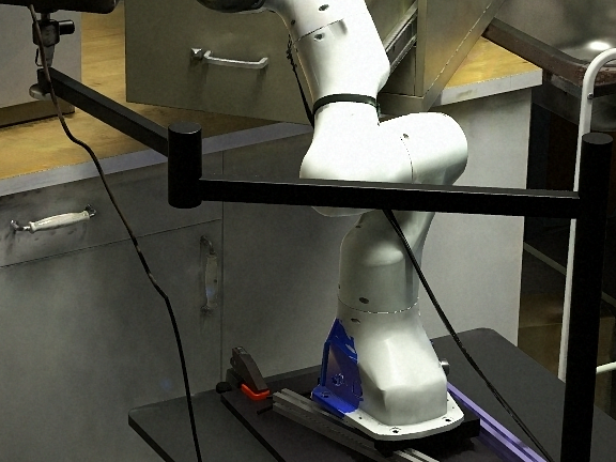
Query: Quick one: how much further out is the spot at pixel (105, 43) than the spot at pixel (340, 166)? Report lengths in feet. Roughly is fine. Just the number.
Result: 4
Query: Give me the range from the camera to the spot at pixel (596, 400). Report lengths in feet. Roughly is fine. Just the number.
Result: 17
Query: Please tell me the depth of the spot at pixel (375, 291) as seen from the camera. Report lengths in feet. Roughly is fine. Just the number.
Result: 11
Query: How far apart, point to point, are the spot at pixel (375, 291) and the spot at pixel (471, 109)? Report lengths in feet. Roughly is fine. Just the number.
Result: 3
